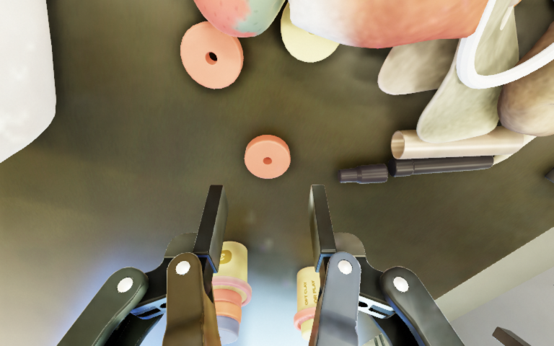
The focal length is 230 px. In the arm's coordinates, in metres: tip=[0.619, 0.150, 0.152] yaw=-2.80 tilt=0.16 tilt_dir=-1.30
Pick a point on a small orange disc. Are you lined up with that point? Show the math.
Small orange disc: pixel (260, 153)
Where the gripper would land: (269, 133)
Offset right in the image ≈ -0.008 m
Offset up in the image ≈ -0.010 m
Image right, in the arm's axes = (cos(yaw), sin(yaw)) = (cos(-2.80), sin(-2.80)) = (-0.942, -0.335)
Image up, in the arm's axes = (-sin(yaw), cos(yaw)) = (0.335, -0.942)
Move = offset right * image right + offset up * image up = -0.008 * (-0.942, -0.335) + (-0.010) * (0.335, -0.942) = (0.004, 0.012) m
New position = tip + move = (0.619, 0.150) + (0.004, 0.012) = (0.623, 0.162) m
Distance to move = sqrt(0.004^2 + 0.012^2) = 0.013 m
Lined up (within 0.02 m)? 0.013 < 0.02, so yes
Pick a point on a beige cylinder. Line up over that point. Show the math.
Beige cylinder: pixel (498, 144)
Where the gripper would land: (269, 133)
Offset right in the image ≈ 0.165 m
Offset up in the image ≈ 0.002 m
Image right, in the arm's axes = (cos(yaw), sin(yaw)) = (cos(-2.80), sin(-2.80)) = (-0.942, -0.335)
Image up, in the arm's axes = (-sin(yaw), cos(yaw)) = (0.335, -0.942)
Move = offset right * image right + offset up * image up = 0.165 * (-0.942, -0.335) + 0.002 * (0.335, -0.942) = (-0.155, -0.057) m
New position = tip + move = (0.619, 0.150) + (-0.155, -0.057) = (0.464, 0.093) m
Distance to move = sqrt((-0.155)^2 + (-0.057)^2) = 0.165 m
Lined up to begin with (within 0.02 m)? 0.165 >= 0.02, so no
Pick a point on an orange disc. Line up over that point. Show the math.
Orange disc: pixel (196, 39)
Where the gripper would land: (269, 133)
Offset right in the image ≈ -0.042 m
Offset up in the image ≈ 0.068 m
Image right, in the arm's axes = (cos(yaw), sin(yaw)) = (cos(-2.80), sin(-2.80)) = (-0.942, -0.335)
Image up, in the arm's axes = (-sin(yaw), cos(yaw)) = (0.335, -0.942)
Move = offset right * image right + offset up * image up = -0.042 * (-0.942, -0.335) + 0.068 * (0.335, -0.942) = (0.062, -0.050) m
New position = tip + move = (0.619, 0.150) + (0.062, -0.050) = (0.681, 0.100) m
Distance to move = sqrt(0.062^2 + (-0.050)^2) = 0.080 m
Lined up to begin with (within 0.02 m)? 0.080 >= 0.02, so no
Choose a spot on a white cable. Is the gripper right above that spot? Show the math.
White cable: pixel (464, 73)
Where the gripper would land: (269, 133)
Offset right in the image ≈ 0.098 m
Offset up in the image ≈ 0.057 m
Image right, in the arm's axes = (cos(yaw), sin(yaw)) = (cos(-2.80), sin(-2.80)) = (-0.942, -0.335)
Image up, in the arm's axes = (-sin(yaw), cos(yaw)) = (0.335, -0.942)
Move = offset right * image right + offset up * image up = 0.098 * (-0.942, -0.335) + 0.057 * (0.335, -0.942) = (-0.073, -0.087) m
New position = tip + move = (0.619, 0.150) + (-0.073, -0.087) = (0.546, 0.063) m
Distance to move = sqrt((-0.073)^2 + (-0.087)^2) = 0.114 m
Lined up (within 0.02 m)? 0.114 >= 0.02, so no
